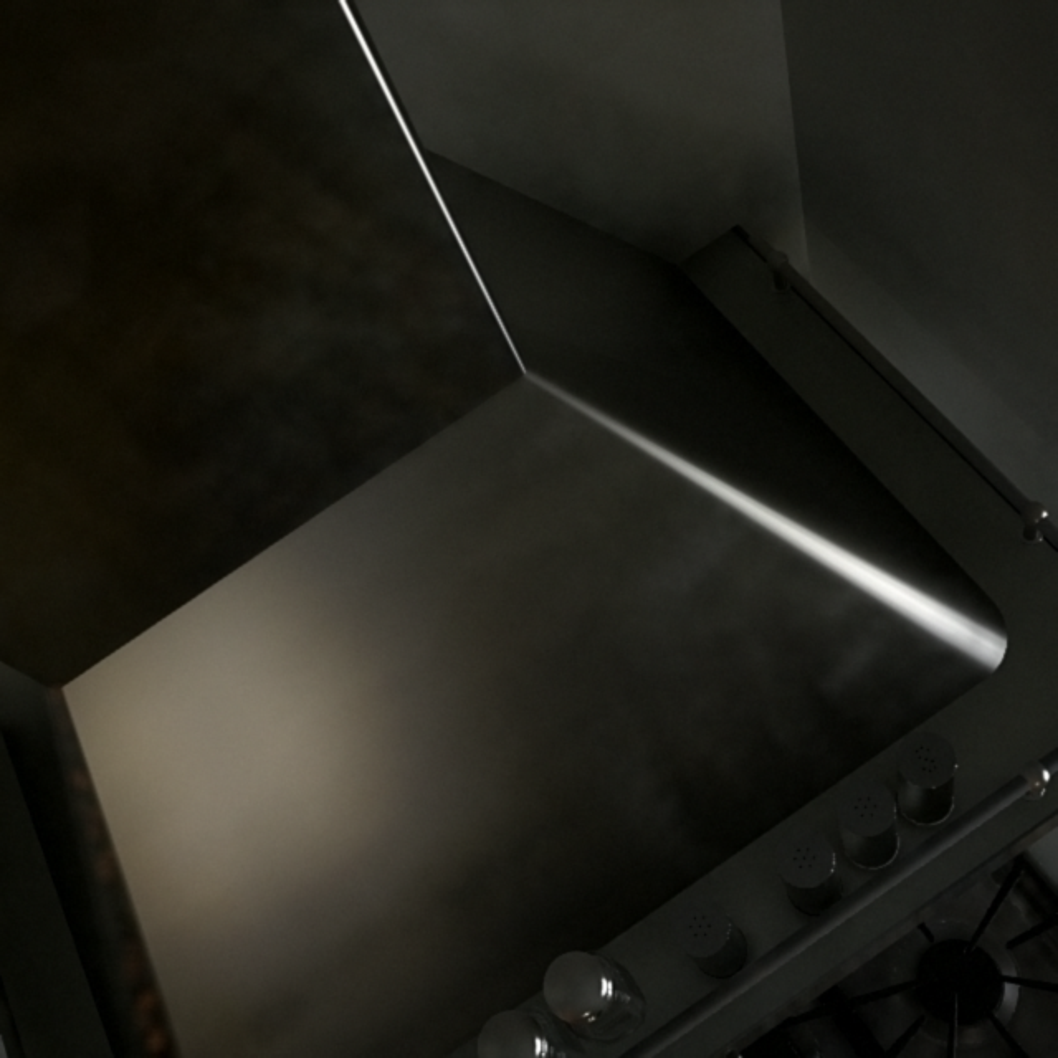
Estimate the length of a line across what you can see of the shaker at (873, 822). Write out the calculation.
Real span ≈ 3.0 cm
Endpoints: (839, 826), (895, 821)
Apparent span = sqrt((895 - 839)^2 + (826 - 821)^2) = 56 px
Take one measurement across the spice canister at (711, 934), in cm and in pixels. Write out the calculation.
Real span ≈ 3.0 cm
Endpoints: (689, 957), (729, 917)
Apparent span = sqrt((729 - 689)^2 + (957 - 917)^2) = 57 px
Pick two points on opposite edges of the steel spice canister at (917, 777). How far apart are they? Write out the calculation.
Real span ≈ 3.2 cm
Endpoints: (895, 777), (955, 777)
Apparent span = 955 - 895 = 60 px
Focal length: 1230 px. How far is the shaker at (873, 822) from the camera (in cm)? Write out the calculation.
Distance from the camera = focal length * real span / apparent span = 1230 * 3.0 / 56 = 65.9 cm
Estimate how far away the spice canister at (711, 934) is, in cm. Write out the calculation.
Distance from the camera = focal length * real span / apparent span = 1230 * 3.0 / 57 = 64.7 cm
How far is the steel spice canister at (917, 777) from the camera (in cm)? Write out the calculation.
Distance from the camera = focal length * real span / apparent span = 1230 * 3.2 / 60 = 65.6 cm
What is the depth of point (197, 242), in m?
0.430
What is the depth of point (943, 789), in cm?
67.1
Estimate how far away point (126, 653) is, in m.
0.569
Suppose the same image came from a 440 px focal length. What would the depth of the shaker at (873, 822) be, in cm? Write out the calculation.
Distance from the camera = focal length * real span / apparent span = 440 * 3.0 / 56 = 23.6 cm
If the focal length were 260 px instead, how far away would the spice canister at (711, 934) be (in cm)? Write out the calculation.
Distance from the camera = focal length * real span / apparent span = 260 * 3.0 / 57 = 13.7 cm
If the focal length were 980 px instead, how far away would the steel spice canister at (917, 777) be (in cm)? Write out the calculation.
Distance from the camera = focal length * real span / apparent span = 980 * 3.2 / 60 = 52.3 cm
